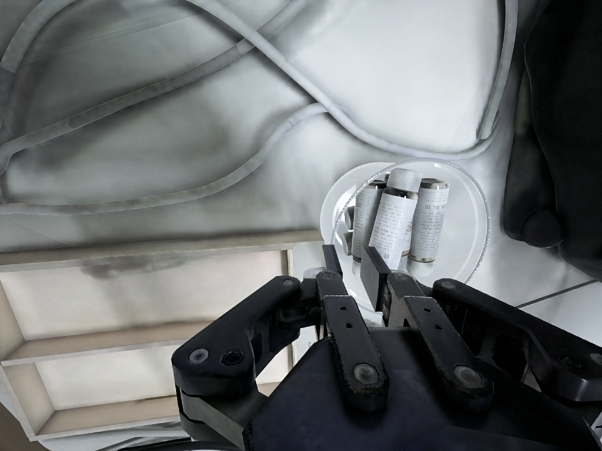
From the camera's point of view, is the surface at [435, 407] or the white bottle near [386, 226] farther away?
the white bottle near [386, 226]
What's the camera depth reading for the power strip cable near [234, 53]? In meters, please.
0.190 m
Check whether the distance from the camera to the surface at [424, 372] is below 0.2 m. Reply YES or NO.
YES
Could you estimate how far the surface at [544, 103] is from the camera? In meters, please.
0.219 m
